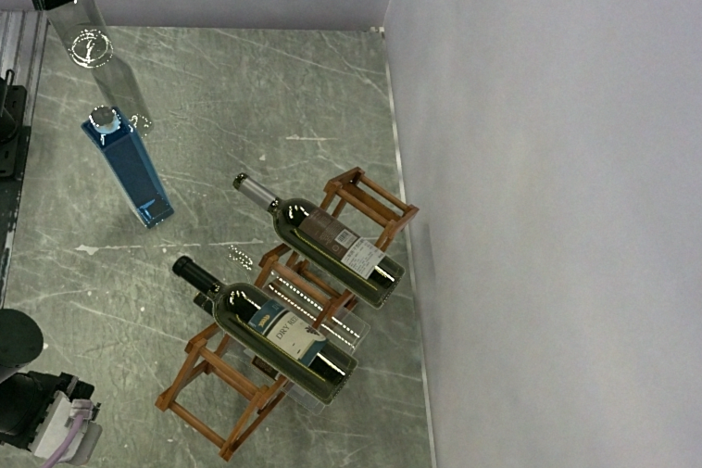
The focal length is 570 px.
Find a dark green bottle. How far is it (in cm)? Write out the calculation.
Position in the image: (297, 350)
Edge pixels: (175, 261), (344, 385)
Apparent size = sqrt((344 - 175)^2 + (385 - 261)^2) = 210 px
Actual size ≈ 29.4 cm
Depth = focal length * actual size / apparent size = 570 * 29.4 / 210 = 79.8 cm
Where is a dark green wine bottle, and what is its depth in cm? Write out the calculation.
Position in the image: (305, 222)
Edge pixels: (235, 177), (393, 290)
Apparent size = sqrt((393 - 235)^2 + (290 - 177)^2) = 194 px
Actual size ≈ 29.3 cm
Depth = focal length * actual size / apparent size = 570 * 29.3 / 194 = 86.1 cm
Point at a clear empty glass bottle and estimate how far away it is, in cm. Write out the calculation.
Position in the image: (127, 94)
Edge pixels: (100, 93), (135, 76)
Apparent size = sqrt((135 - 100)^2 + (93 - 76)^2) = 39 px
Actual size ≈ 7.0 cm
Depth = focal length * actual size / apparent size = 570 * 7.0 / 39 = 102.3 cm
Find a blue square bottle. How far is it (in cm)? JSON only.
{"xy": [132, 168], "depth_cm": 87.6}
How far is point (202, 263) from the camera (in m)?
1.048
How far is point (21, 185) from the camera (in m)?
1.054
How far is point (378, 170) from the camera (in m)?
1.174
